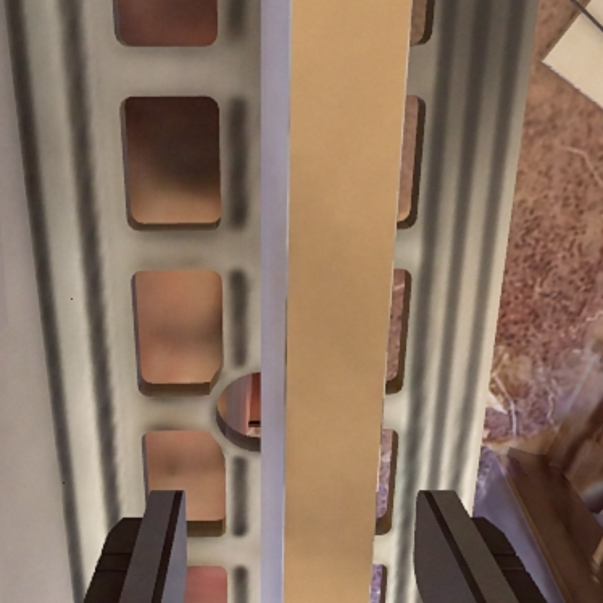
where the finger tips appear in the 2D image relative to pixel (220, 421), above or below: Below
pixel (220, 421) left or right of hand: Left
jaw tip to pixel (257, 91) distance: 12 centimetres
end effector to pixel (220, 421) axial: 10 centimetres
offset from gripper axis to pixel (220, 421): Left: 2 centimetres, down: 3 centimetres
